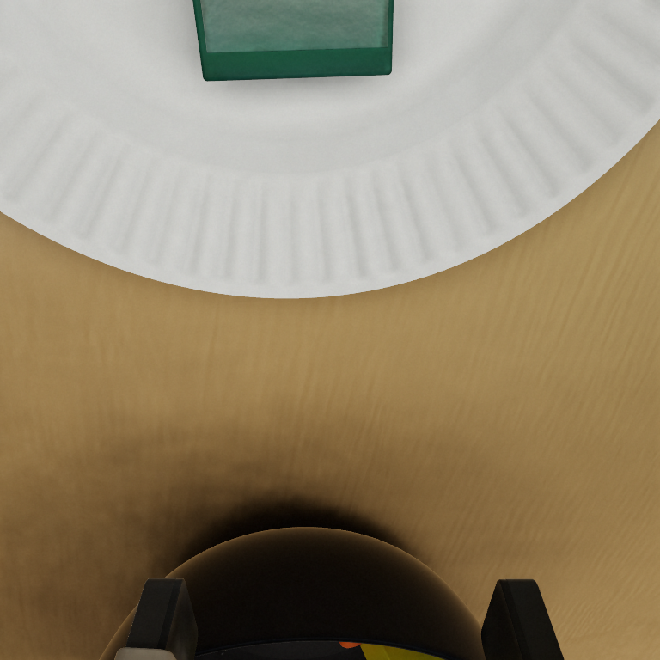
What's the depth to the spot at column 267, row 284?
The spot at column 267, row 284 sits about 143 mm away.
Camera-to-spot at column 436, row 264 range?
Roughly 142 mm.
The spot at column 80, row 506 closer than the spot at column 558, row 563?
yes
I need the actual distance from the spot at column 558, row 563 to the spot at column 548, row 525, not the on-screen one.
Roughly 29 mm.
